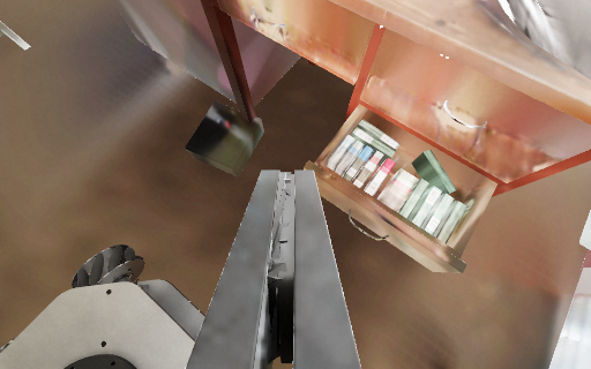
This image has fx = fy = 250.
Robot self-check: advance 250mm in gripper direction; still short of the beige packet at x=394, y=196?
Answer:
yes
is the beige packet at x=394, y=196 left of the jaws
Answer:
no
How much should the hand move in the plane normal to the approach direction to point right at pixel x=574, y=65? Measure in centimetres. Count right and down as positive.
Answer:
+30.6, -4.3
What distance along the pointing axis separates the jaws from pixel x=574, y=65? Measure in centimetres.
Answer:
22.4
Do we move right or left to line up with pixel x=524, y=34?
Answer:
right
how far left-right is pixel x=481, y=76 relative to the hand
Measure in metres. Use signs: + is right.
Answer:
+0.246
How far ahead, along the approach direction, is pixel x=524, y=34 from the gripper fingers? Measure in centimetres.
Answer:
26.1
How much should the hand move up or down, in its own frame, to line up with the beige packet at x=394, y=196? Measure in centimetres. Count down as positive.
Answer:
+18.6
